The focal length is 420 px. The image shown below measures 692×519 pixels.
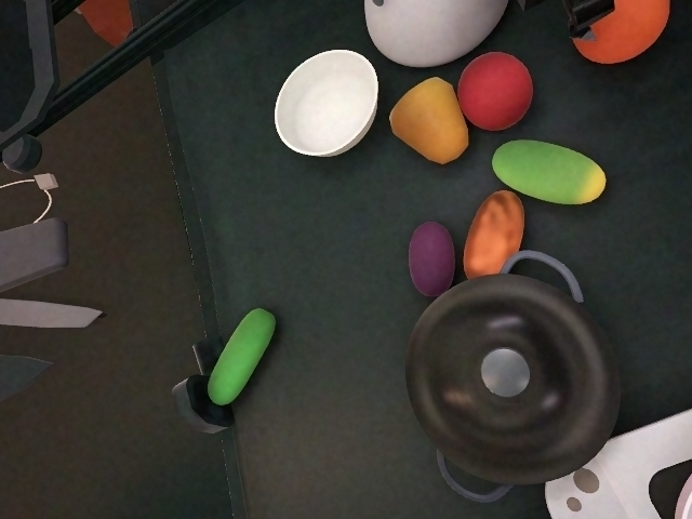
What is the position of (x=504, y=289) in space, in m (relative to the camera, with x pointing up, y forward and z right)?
(-0.018, 0.242, 0.094)

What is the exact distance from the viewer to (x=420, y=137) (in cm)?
31.3

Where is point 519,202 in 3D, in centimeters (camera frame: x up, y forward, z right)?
(4.0, 28.6, 12.1)

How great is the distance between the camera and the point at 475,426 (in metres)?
0.228

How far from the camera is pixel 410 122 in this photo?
1.015 ft

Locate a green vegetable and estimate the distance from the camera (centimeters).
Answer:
(567, 165), 26.9 centimeters

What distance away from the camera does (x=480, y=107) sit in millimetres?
297

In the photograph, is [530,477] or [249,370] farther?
[249,370]

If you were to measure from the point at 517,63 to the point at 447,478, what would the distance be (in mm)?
280

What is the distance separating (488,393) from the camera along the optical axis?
0.226 meters

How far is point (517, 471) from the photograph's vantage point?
223mm

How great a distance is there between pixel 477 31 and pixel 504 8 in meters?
0.032

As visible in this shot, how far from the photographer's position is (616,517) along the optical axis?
22.4 centimetres

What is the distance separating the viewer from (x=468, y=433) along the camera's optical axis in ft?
0.754

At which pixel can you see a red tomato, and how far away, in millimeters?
(490, 96), 290 millimeters

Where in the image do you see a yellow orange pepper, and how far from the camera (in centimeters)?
(442, 140), 30.7 centimeters

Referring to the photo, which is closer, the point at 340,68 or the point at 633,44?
the point at 633,44

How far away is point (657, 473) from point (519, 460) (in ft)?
0.248

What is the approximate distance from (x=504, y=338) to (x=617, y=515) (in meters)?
0.115

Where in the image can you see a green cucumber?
[234,356]

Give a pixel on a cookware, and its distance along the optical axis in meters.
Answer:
(537, 411), 0.216 meters

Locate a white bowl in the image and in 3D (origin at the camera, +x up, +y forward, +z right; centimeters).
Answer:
[331, 95], at (15.6, 39.5, -1.4)

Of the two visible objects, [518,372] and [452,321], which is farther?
[452,321]
